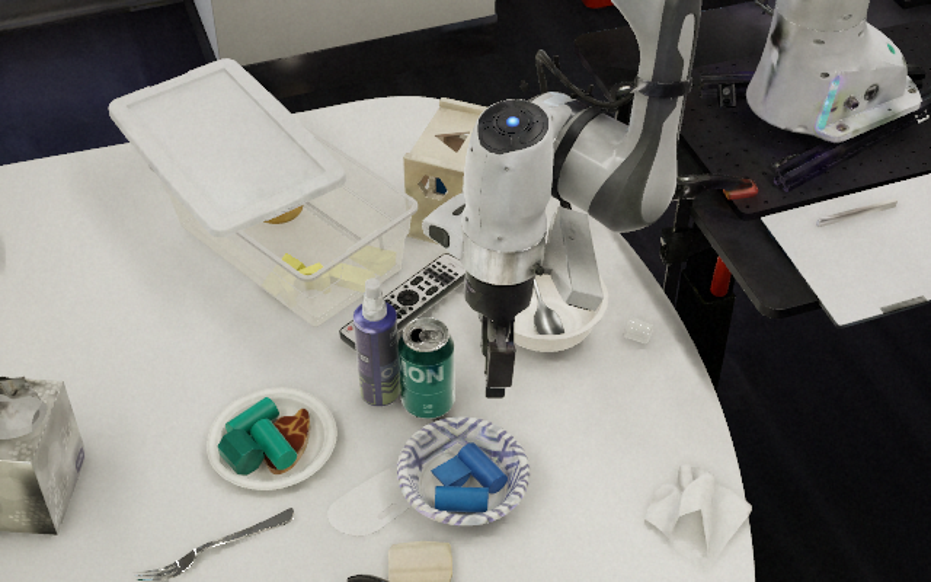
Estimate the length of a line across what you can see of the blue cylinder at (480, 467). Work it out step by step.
Physical span ~ 6.6 cm
Opposite edges: (461, 448), (502, 488)
Span in the image = sqrt((502 - 461)**2 + (488 - 448)**2) = 57 px
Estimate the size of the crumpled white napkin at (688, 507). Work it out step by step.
Physical span ~ 9.9 cm
Opposite edges: (660, 485), (729, 539)
Span in the image = sqrt((729 - 660)**2 + (539 - 485)**2) = 88 px
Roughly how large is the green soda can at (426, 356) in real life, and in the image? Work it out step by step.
Physical span ~ 12.6 cm
Opposite edges: (426, 317), (426, 418)
Span in the image = 418 - 317 = 101 px
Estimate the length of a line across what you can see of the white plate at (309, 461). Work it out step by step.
Physical span ~ 15.2 cm
Opposite edges: (209, 459), (333, 418)
Span in the image = sqrt((333 - 209)**2 + (459 - 418)**2) = 131 px
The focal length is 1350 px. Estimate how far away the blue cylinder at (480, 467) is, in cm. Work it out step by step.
Depth = focal length * physical span / span in the image = 1350 * 6.6 / 57 = 156.3 cm
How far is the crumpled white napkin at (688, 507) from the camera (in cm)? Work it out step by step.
Depth = focal length * physical span / span in the image = 1350 * 9.9 / 88 = 151.9 cm
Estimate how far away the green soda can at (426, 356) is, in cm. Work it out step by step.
Depth = focal length * physical span / span in the image = 1350 * 12.6 / 101 = 168.4 cm
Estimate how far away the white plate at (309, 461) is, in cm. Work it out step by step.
Depth = focal length * physical span / span in the image = 1350 * 15.2 / 131 = 156.6 cm
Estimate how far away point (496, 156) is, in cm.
127.8
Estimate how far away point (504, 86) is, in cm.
337.5
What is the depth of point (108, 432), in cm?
162.1
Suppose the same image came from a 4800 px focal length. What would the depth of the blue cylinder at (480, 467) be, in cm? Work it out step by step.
Depth = focal length * physical span / span in the image = 4800 * 6.6 / 57 = 555.8 cm
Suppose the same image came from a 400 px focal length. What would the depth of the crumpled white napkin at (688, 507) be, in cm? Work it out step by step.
Depth = focal length * physical span / span in the image = 400 * 9.9 / 88 = 45.0 cm
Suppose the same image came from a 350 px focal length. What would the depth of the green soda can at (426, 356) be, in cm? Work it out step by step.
Depth = focal length * physical span / span in the image = 350 * 12.6 / 101 = 43.7 cm
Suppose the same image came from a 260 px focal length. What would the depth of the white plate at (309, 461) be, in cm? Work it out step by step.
Depth = focal length * physical span / span in the image = 260 * 15.2 / 131 = 30.2 cm
